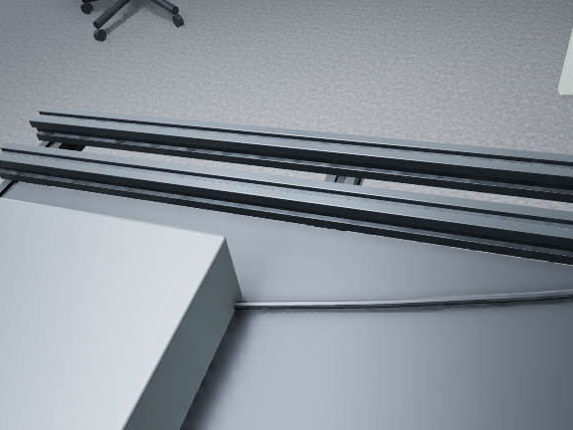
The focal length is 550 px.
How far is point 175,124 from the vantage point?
0.603 meters

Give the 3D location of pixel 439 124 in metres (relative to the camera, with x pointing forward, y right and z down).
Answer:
(1.764, 0.481, -0.284)

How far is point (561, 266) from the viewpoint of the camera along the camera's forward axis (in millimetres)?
437

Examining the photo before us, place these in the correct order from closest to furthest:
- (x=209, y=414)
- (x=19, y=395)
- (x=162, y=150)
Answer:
(x=19, y=395) < (x=209, y=414) < (x=162, y=150)

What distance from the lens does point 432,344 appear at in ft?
1.316

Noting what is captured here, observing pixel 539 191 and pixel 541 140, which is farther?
pixel 541 140

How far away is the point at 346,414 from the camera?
1.218ft

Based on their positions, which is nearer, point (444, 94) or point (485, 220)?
point (485, 220)

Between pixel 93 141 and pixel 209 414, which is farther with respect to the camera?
pixel 93 141

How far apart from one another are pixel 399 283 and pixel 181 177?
231 millimetres

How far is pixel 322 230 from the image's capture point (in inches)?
19.48

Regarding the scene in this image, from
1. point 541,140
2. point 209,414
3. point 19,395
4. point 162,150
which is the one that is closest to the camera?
point 19,395

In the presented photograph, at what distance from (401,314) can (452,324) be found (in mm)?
37

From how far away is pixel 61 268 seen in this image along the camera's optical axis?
1.323ft

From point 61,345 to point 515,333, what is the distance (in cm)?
31.2

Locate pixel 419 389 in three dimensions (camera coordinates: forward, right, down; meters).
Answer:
(0.378, 0.090, 0.118)

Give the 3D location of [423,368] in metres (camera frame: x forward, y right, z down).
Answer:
(0.389, 0.095, 0.107)

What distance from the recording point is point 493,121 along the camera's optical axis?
1741 mm

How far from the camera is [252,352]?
1.357 feet

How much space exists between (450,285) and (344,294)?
82mm

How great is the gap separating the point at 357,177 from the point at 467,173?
4.02 inches

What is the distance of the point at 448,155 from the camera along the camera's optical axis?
517 millimetres

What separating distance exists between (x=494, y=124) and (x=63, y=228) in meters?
1.559
